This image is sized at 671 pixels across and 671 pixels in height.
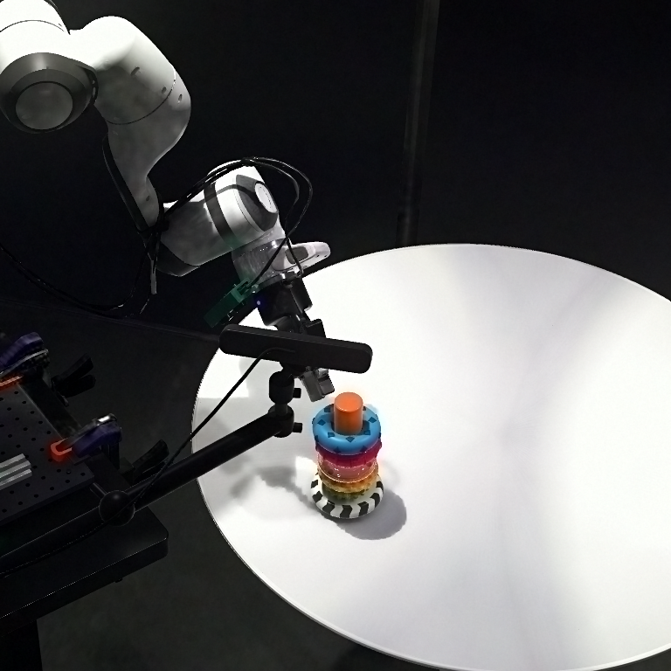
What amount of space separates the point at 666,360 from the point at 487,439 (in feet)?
1.17

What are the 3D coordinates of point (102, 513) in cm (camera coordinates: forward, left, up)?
(188.7, 25.4, -19.4)

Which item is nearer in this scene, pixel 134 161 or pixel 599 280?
pixel 134 161

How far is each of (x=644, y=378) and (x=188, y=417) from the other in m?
1.64

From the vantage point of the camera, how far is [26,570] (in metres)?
2.39

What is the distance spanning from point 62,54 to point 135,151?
19.7 centimetres

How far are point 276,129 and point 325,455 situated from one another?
62.49 inches

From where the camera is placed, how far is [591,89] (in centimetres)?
362.2

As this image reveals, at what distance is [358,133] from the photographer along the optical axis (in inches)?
150.71

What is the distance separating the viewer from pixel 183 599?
3.73m

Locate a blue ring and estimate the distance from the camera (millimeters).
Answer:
(326, 435), 2402 millimeters

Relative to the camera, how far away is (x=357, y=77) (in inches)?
146.92

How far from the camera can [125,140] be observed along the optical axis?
221.4cm

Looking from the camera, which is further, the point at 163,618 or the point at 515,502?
the point at 163,618

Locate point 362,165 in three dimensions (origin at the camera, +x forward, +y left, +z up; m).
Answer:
(3.884, -0.060, 0.382)

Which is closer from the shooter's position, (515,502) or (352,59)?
(515,502)

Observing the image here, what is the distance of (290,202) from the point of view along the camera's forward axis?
13.128 ft

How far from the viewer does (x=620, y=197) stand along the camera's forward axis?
3.78m
